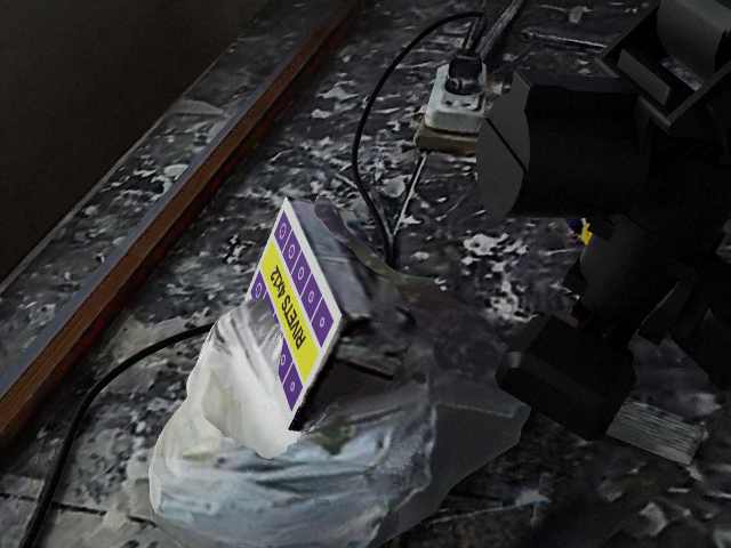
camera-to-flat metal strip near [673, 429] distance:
52.0 cm
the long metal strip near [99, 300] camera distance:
63.9 cm
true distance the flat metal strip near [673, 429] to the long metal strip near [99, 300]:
40.3 cm
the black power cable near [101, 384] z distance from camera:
57.8 cm
